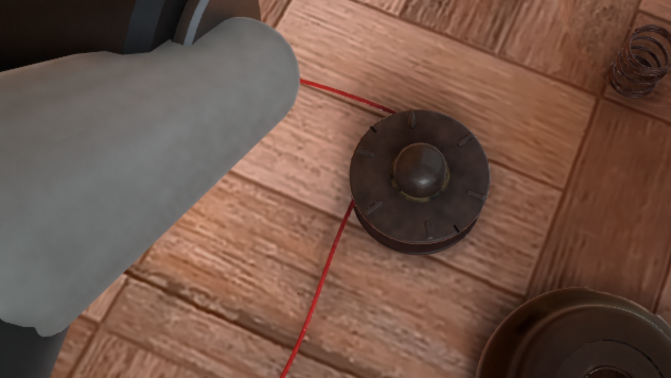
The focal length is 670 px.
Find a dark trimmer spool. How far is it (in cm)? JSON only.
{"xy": [431, 182], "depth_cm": 25.4}
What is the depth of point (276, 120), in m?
0.13
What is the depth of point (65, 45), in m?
0.11
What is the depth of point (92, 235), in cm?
9.3
